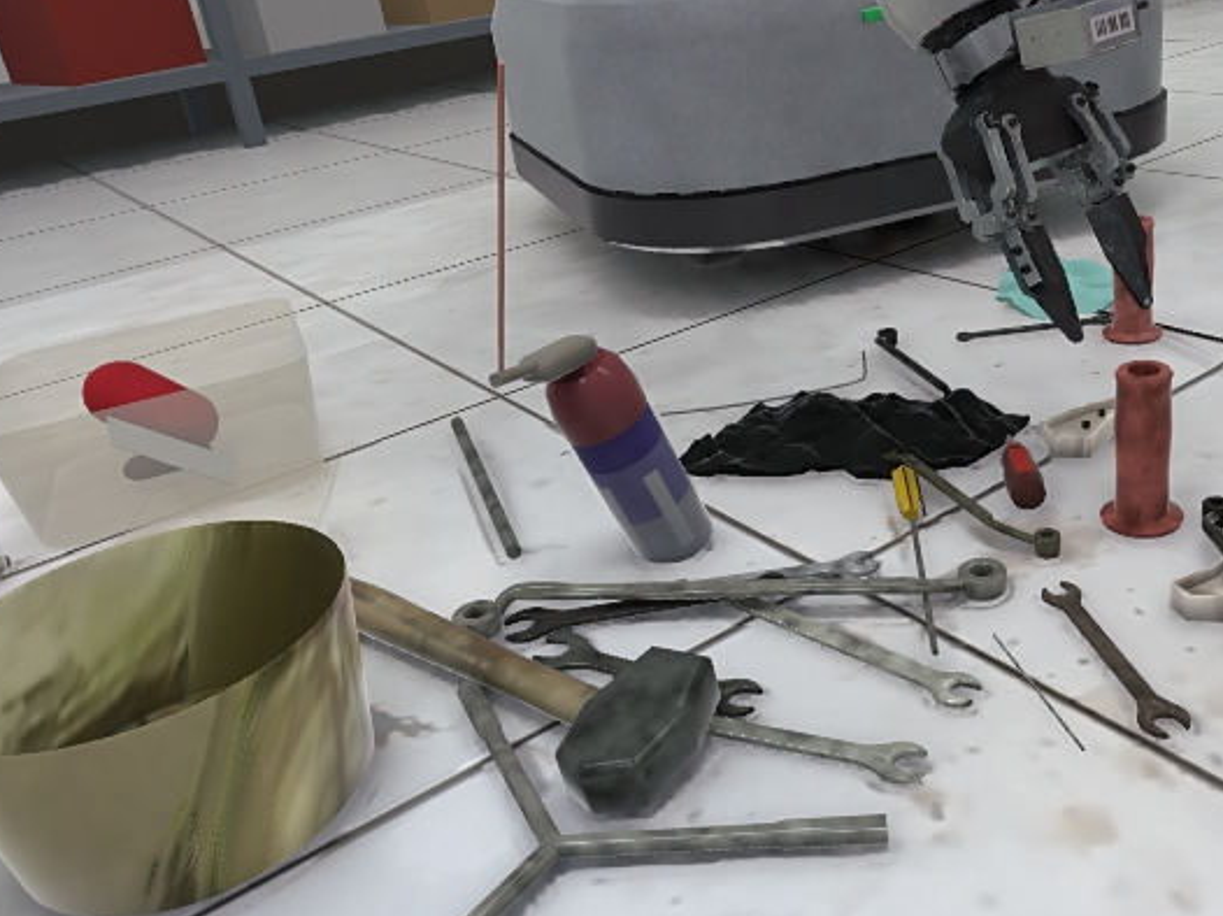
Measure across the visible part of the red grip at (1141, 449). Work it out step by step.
Actual size ~ 9.2 cm
Edge pixels: (1141, 360), (1141, 539)
Size in the image = 539 - 360 = 179 px
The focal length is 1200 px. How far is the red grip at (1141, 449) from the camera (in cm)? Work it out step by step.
Distance from the camera = focal length * actual size / size in the image = 1200 * 9.2 / 179 = 61.7 cm
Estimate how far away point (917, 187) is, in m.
1.005
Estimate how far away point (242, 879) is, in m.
0.462
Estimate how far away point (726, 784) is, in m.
0.486
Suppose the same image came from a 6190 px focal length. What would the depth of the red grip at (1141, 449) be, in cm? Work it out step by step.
Distance from the camera = focal length * actual size / size in the image = 6190 * 9.2 / 179 = 318.1 cm
